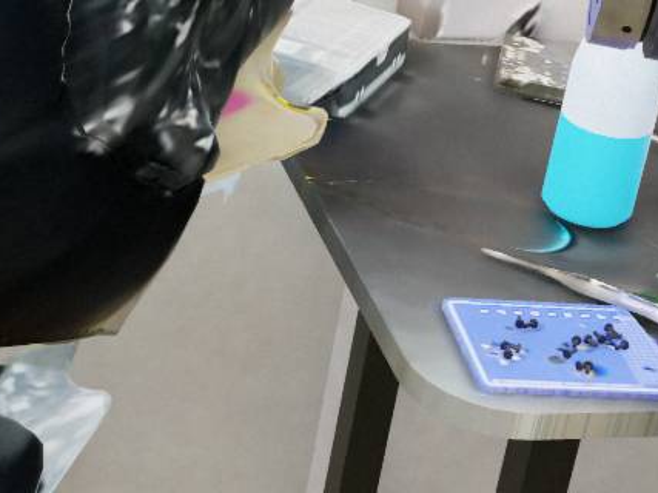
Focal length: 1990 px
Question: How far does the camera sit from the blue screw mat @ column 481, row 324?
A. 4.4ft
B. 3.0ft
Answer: A. 4.4ft

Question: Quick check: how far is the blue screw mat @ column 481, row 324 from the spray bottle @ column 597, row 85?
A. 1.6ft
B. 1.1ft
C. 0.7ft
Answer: C. 0.7ft

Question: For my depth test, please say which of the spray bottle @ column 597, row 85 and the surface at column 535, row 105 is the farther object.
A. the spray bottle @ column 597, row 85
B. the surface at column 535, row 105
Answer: B. the surface at column 535, row 105

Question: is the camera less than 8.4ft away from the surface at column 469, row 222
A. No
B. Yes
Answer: B. Yes

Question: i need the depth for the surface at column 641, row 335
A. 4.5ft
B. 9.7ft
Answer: A. 4.5ft

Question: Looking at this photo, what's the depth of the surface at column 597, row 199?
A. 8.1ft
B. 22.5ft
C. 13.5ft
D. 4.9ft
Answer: D. 4.9ft

